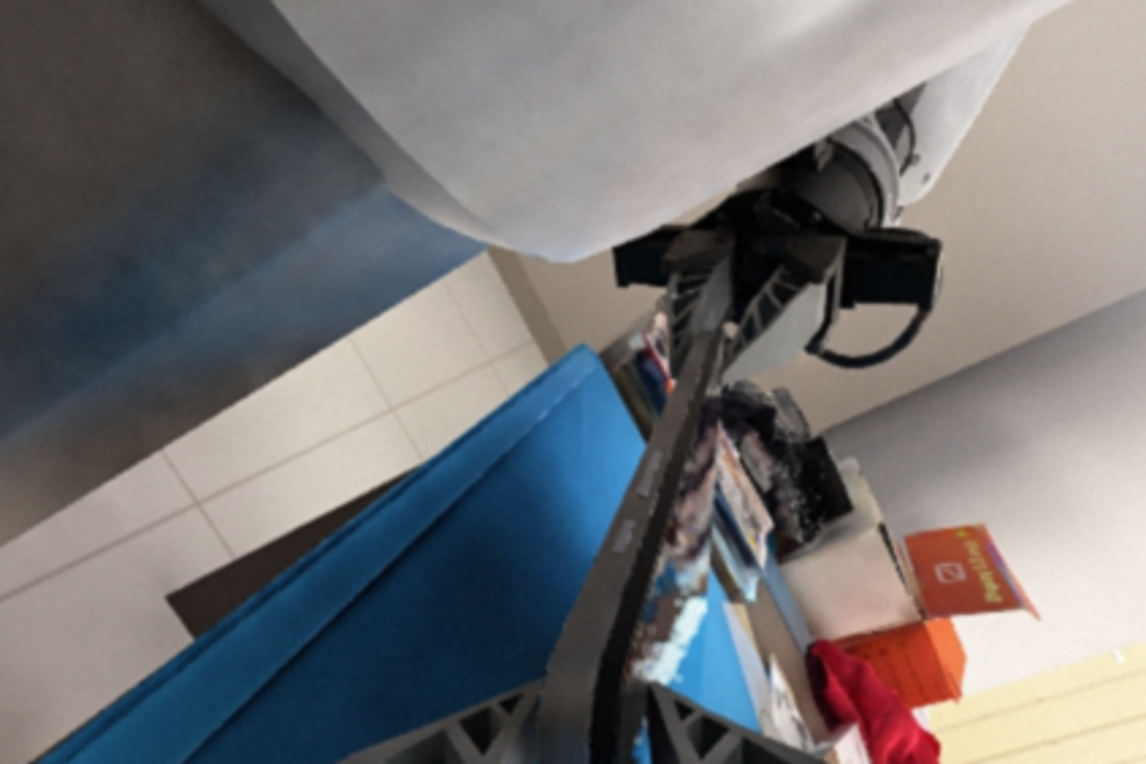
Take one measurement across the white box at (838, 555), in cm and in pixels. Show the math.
Actual span ≈ 9.5 cm
Opposite edges: (783, 577), (882, 539)
Apparent span = sqrt((882 - 783)^2 + (577 - 539)^2) = 106 px
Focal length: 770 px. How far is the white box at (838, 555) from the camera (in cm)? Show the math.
Depth = focal length * actual span / apparent span = 770 * 9.5 / 106 = 69.0 cm
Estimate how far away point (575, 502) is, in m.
0.34
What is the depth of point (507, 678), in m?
0.24
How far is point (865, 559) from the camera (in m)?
0.71
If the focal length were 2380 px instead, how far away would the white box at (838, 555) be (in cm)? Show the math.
Depth = focal length * actual span / apparent span = 2380 * 9.5 / 106 = 213.3 cm
